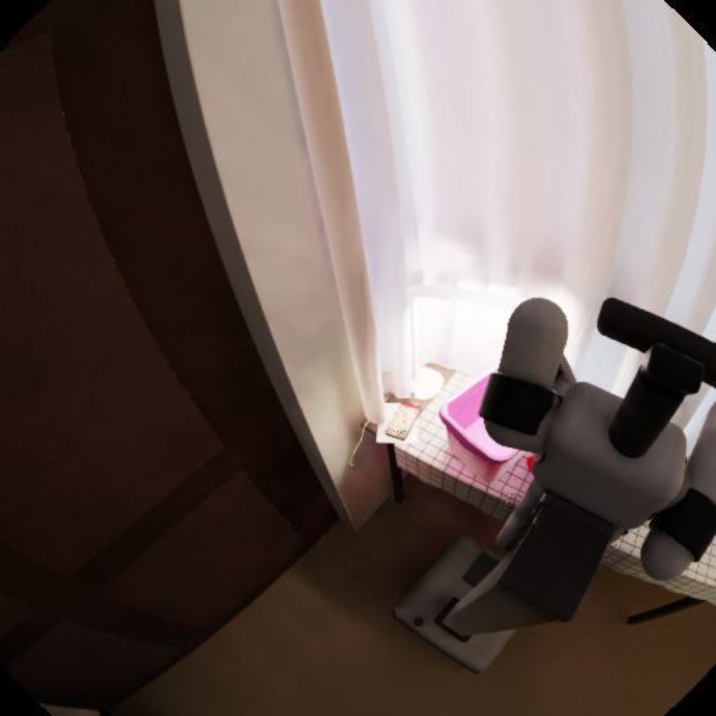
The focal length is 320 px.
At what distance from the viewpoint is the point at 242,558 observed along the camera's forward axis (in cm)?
104.9

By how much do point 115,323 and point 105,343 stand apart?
45 mm

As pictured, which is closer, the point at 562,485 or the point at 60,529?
the point at 562,485

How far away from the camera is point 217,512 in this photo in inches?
34.76

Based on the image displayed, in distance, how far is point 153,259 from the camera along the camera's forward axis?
1.786 feet

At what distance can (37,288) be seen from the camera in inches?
14.35

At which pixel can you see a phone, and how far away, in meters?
(403, 413), 1.105 meters

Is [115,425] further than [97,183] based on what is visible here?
Yes

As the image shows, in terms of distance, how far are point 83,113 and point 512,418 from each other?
0.84 meters

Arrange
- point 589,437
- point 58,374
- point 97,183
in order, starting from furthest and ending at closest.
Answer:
point 58,374 → point 97,183 → point 589,437

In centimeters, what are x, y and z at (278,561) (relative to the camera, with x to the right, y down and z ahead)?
(-36.0, 92.8, 125.0)

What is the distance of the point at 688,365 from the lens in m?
0.17

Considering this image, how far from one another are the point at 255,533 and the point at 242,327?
795 mm

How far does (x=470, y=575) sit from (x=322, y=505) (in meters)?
0.73

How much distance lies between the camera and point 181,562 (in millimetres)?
814

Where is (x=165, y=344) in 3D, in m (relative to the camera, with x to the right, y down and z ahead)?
(-0.425, -0.029, 0.630)

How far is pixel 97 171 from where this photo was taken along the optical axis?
1.260ft

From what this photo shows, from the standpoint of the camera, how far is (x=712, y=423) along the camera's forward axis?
222 millimetres
